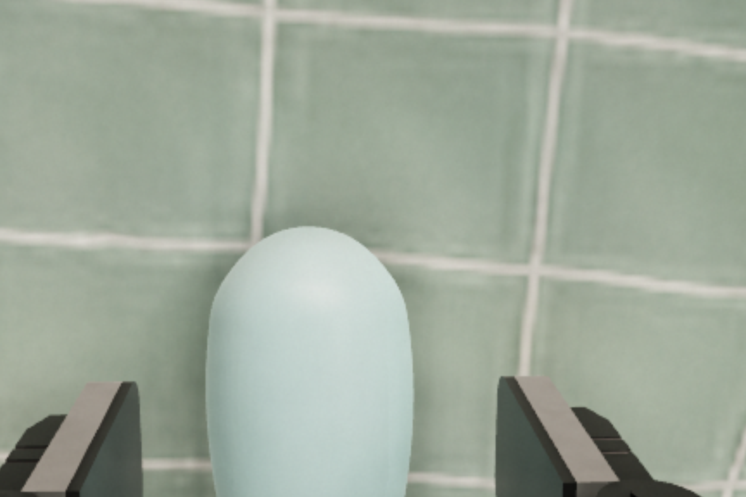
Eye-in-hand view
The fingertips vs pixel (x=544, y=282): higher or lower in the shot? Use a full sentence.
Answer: In the shot, the fingertips appear lower than pixel (x=544, y=282).
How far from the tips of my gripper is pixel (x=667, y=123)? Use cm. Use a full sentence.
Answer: Pixel (x=667, y=123) is located 7.7 centimetres from the end effector's fingertips.
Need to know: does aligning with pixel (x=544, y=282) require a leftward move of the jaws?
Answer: nope
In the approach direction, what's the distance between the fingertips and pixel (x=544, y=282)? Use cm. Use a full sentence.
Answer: The approach-axis offset between the TCP and pixel (x=544, y=282) is 2.3 centimetres.
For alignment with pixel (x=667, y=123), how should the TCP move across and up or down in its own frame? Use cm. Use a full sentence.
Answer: To line the gripper up with pixel (x=667, y=123) in its own frame, it should move 5.7 centimetres to the right and 4.5 centimetres up.
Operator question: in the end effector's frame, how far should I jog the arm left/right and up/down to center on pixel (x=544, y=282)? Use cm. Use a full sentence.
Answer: The in-plane displacement from the gripper axis to pixel (x=544, y=282) amounts to 3.8 centimetres to the right and 1.9 centimetres up.
